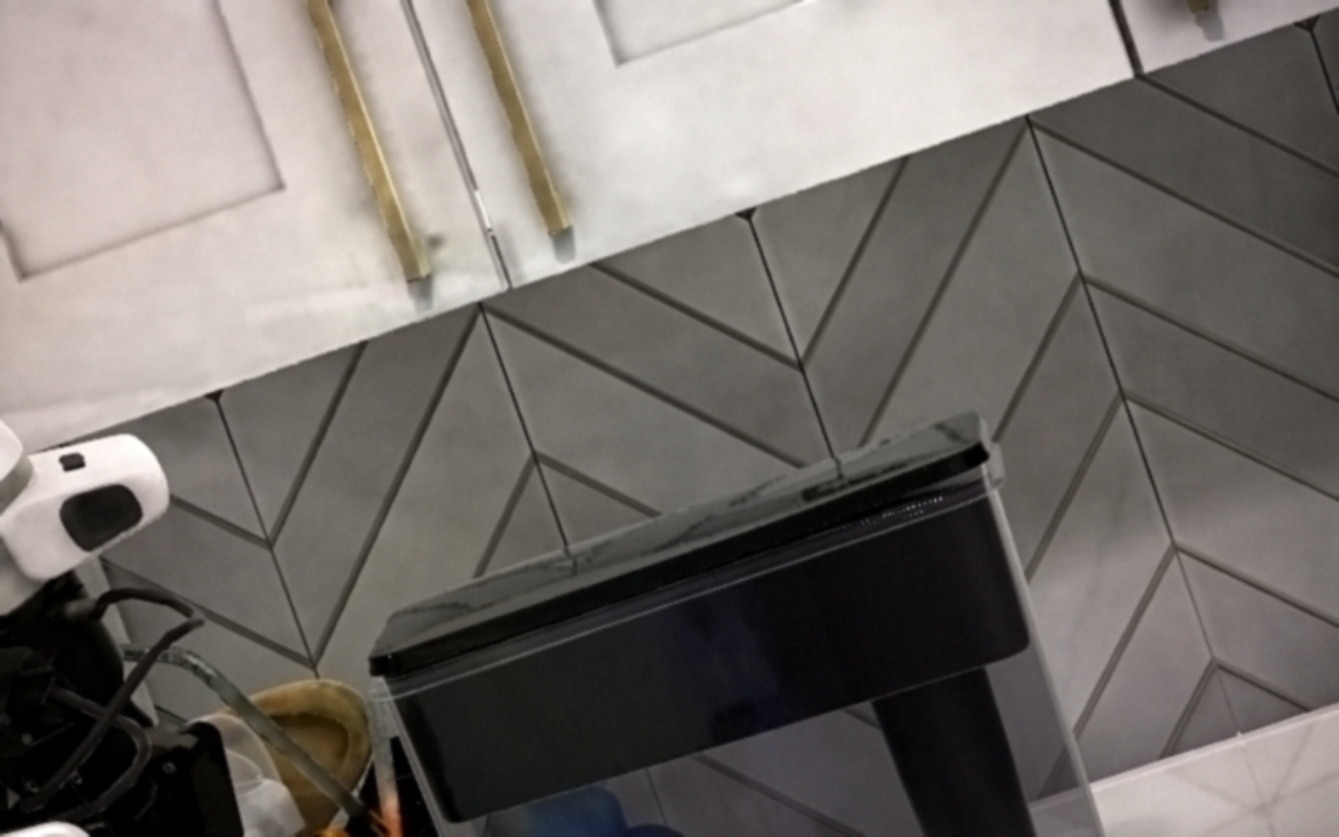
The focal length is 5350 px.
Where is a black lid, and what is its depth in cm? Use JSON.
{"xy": [614, 560], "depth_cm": 231.2}
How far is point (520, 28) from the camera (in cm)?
243.3
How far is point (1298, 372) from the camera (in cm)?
275.2
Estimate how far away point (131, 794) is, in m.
2.17
